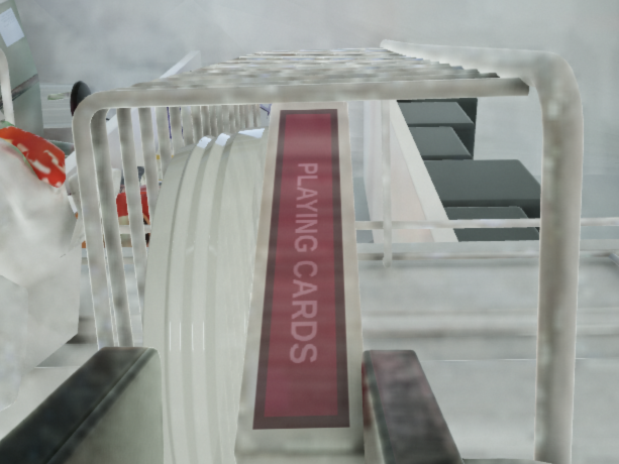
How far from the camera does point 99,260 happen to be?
0.102m

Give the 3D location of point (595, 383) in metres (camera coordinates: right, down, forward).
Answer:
(0.107, 0.057, 0.260)

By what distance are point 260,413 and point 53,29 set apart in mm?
1607

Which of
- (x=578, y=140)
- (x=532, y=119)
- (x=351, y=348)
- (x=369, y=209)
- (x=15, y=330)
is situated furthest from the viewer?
(x=532, y=119)

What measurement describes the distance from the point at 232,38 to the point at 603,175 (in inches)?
35.77

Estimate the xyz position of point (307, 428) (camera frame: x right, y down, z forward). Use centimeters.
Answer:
(0.0, 2.6, 9.4)

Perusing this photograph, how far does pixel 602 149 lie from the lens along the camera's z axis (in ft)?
5.306

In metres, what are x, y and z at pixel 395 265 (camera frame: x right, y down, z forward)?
(0.048, 0.019, 0.391)

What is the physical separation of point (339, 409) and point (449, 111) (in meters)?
1.029

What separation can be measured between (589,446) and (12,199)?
0.215 m

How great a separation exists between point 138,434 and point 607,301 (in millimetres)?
298

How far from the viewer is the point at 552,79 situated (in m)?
0.078

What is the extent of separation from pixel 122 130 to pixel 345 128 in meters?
0.052

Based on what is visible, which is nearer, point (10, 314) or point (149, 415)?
point (149, 415)

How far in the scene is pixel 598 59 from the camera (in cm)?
153.8

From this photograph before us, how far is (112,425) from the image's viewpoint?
0.236 feet

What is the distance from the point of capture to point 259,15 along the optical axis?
1.517 meters

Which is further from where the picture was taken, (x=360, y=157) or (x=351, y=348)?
(x=360, y=157)

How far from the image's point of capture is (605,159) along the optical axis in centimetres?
162.6

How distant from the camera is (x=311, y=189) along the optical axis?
0.136 meters

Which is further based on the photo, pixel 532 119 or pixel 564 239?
pixel 532 119

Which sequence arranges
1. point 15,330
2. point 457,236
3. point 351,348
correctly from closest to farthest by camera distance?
point 351,348
point 15,330
point 457,236

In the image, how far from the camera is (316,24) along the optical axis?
1.521 m
